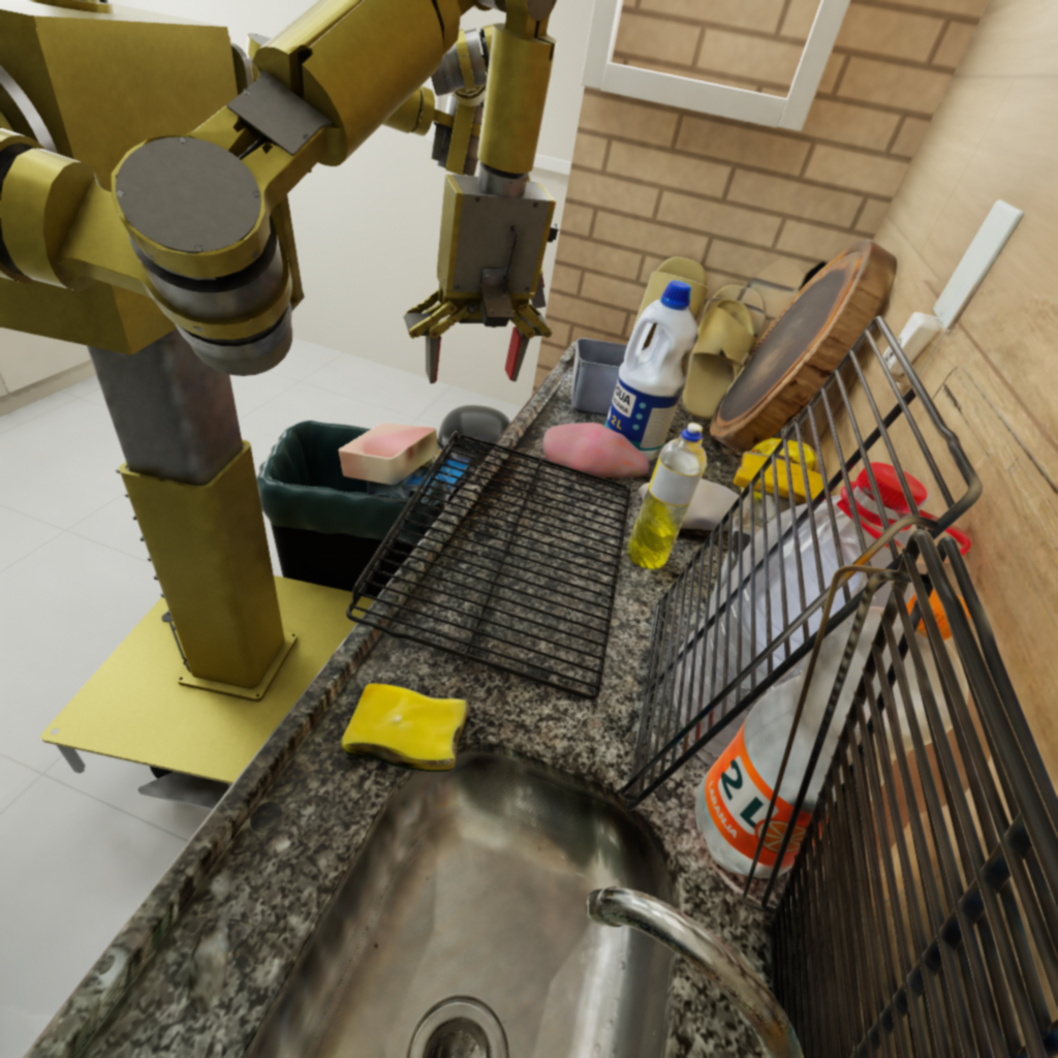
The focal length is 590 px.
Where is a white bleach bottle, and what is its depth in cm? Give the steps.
Position in the image: (633, 404)
Edges: (621, 365), (684, 387)
Span in pixels = sqrt((684 - 621)**2 + (387 - 365)**2) = 67 px
Physical span ~ 11.2 cm
Distance = focal length * physical span / span in pixels = 590 * 11.2 / 67 = 98.6 cm
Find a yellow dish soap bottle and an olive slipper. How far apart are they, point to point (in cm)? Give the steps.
Yellow dish soap bottle: pixel (673, 496), depth ~ 75.4 cm
Olive slipper: pixel (713, 377), depth ~ 119.7 cm
Offset in the image plane ~ 32.5 cm
Depth offset = 119.7 - 75.4 = 44.3 cm
Straight-line distance = sqrt(offset in the image plane**2 + depth offset**2) = sqrt(32.5**2 + 44.3**2) = 54.9 cm
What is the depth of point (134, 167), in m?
0.311
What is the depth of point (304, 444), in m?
1.548
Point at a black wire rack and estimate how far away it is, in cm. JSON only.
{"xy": [723, 722], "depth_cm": 45.0}
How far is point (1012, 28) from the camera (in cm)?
74.1
